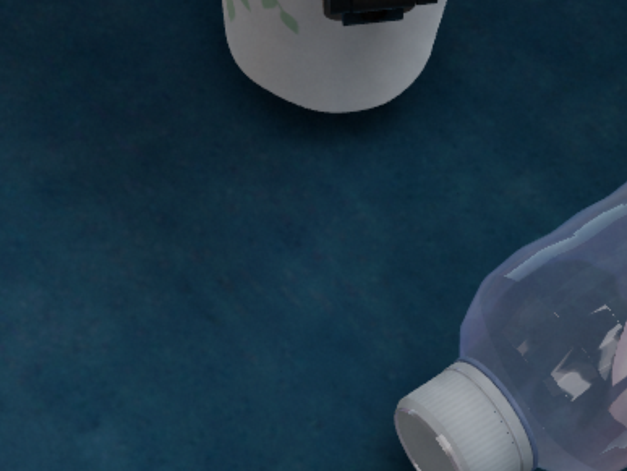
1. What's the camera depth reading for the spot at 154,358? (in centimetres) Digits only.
100.1
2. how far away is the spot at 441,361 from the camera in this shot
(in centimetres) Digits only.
100.1
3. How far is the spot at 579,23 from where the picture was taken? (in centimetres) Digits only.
105.5
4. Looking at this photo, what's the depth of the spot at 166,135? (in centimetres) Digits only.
103.7
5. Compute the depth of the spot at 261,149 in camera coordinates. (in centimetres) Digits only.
103.4
